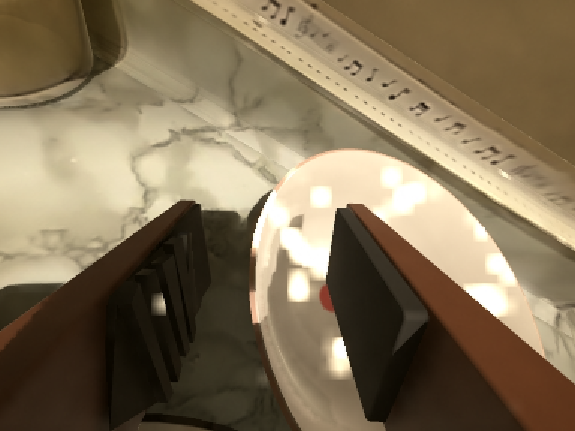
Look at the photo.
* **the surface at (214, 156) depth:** 13.9cm
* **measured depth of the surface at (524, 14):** 10.2cm
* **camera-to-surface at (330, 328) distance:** 11.3cm
